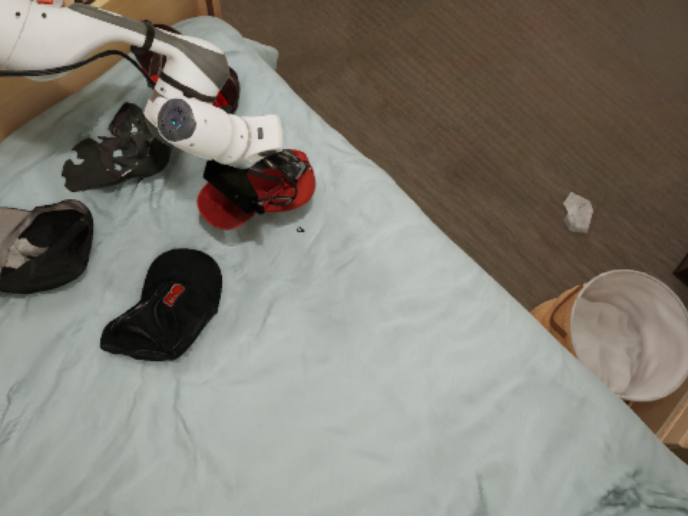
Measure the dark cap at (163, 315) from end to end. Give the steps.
True size ≈ 25.9 cm
Edge pixels: (133, 358), (208, 255)
Apparent size = √((208 − 133)² + (358 − 255)²) = 127 px
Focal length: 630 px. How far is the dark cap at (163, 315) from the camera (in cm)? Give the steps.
Depth = focal length × true size / apparent size = 630 × 25.9 / 127 = 128.5 cm
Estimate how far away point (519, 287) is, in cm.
229.3
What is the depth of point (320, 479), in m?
1.264
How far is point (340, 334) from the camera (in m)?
1.349
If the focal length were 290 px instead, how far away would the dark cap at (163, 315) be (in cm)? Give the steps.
Depth = focal length × true size / apparent size = 290 × 25.9 / 127 = 59.1 cm
